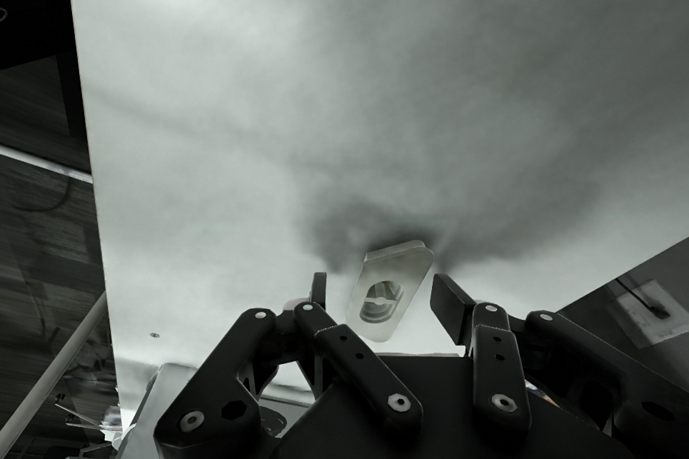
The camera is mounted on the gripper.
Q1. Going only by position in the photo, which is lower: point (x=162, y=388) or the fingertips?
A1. Point (x=162, y=388)

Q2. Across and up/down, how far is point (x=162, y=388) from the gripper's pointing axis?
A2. Left 17.8cm / down 12.6cm

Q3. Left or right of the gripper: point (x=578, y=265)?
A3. Right

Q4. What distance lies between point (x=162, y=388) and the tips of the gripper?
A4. 22.4cm

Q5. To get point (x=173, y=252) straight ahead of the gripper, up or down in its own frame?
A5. Up

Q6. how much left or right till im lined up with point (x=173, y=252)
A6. Left 12.2cm

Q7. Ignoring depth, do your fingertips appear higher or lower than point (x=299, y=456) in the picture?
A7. Higher

